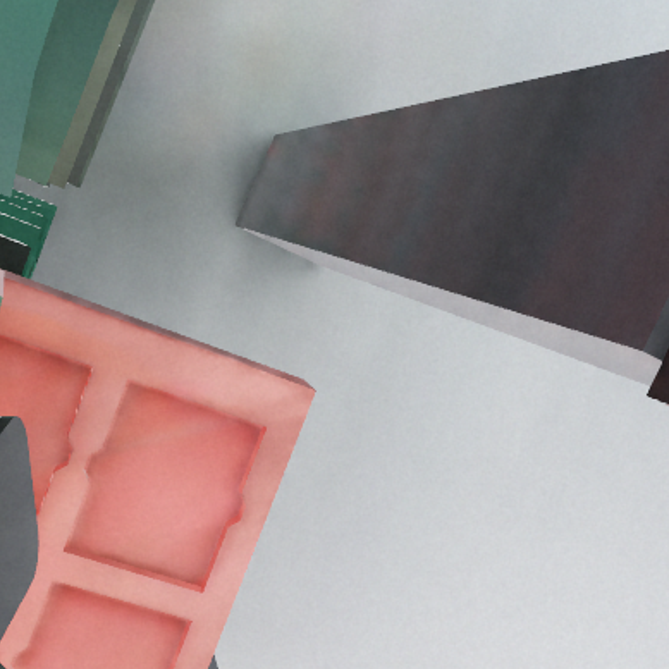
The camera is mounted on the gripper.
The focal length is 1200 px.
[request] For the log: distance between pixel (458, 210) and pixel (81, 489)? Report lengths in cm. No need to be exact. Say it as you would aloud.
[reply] thirty-one centimetres
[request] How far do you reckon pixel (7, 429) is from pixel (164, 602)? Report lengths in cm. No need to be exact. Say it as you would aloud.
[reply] forty-eight centimetres
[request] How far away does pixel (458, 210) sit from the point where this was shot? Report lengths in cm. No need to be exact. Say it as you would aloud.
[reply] seventy-seven centimetres
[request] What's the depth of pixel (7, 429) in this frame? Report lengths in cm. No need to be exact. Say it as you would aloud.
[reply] fourteen centimetres
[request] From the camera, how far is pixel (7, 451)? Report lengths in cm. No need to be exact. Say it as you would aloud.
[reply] fourteen centimetres
